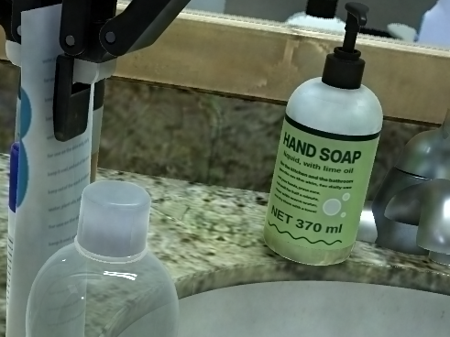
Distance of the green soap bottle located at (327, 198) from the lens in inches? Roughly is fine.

I'd say 26 in.

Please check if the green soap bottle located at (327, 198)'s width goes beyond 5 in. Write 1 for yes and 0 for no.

0

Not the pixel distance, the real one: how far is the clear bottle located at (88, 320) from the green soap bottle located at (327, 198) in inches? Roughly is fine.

roughly 14 in

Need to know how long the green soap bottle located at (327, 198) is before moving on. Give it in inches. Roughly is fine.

That's around 5 in.

